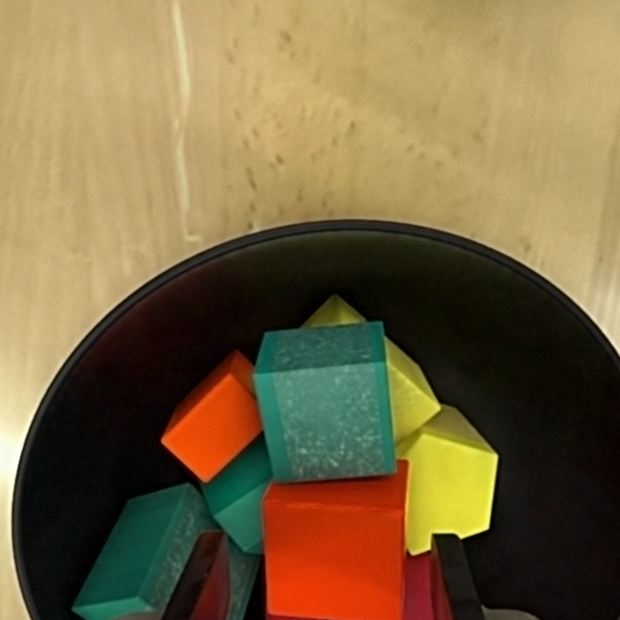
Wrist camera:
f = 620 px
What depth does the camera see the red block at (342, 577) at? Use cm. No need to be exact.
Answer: Its depth is about 16 cm.
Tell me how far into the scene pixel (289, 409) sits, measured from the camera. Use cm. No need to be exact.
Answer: That's 15 cm.
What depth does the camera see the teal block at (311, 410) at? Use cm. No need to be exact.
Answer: 15 cm, roughly.
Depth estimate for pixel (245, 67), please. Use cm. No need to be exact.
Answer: Its depth is about 20 cm.
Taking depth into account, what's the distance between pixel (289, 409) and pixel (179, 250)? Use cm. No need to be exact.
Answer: That's roughly 8 cm.
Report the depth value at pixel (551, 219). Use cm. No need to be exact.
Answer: It's 21 cm away.
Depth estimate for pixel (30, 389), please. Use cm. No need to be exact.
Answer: Looks like 22 cm.
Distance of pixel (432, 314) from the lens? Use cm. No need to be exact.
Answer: Estimated at 20 cm.
